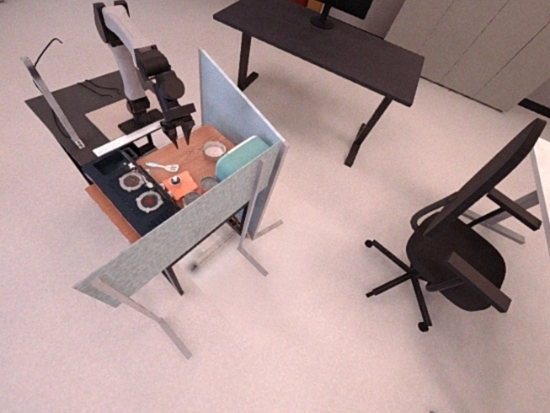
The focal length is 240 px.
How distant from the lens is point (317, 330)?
1481 millimetres

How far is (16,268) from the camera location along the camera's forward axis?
1267 mm

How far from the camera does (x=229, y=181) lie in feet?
2.624

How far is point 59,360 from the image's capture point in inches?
44.37

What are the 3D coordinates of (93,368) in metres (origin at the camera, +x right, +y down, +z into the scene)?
(-0.896, 0.793, 1.143)

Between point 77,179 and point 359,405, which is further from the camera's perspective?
point 77,179

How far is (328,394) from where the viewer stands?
4.374 ft

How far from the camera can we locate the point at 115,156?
0.917m

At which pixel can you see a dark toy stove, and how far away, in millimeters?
(118, 184), 848 millimeters

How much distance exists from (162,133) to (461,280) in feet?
7.088

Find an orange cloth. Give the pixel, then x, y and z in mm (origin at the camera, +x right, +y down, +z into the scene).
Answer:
[184,177], at (-369, -119, 962)

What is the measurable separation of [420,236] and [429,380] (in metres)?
0.851

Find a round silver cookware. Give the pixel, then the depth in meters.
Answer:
[210,153], 1.062 meters

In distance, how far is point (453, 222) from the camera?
150.2 cm

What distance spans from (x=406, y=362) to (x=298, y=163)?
1542 millimetres

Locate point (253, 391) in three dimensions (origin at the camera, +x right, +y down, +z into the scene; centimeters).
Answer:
(-11.4, 94.7, 125.8)

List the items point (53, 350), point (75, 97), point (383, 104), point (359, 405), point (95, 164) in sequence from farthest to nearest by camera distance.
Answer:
point (383, 104), point (359, 405), point (53, 350), point (75, 97), point (95, 164)

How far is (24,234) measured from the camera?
4.460 ft

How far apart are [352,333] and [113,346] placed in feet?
4.375

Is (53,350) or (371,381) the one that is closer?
(53,350)
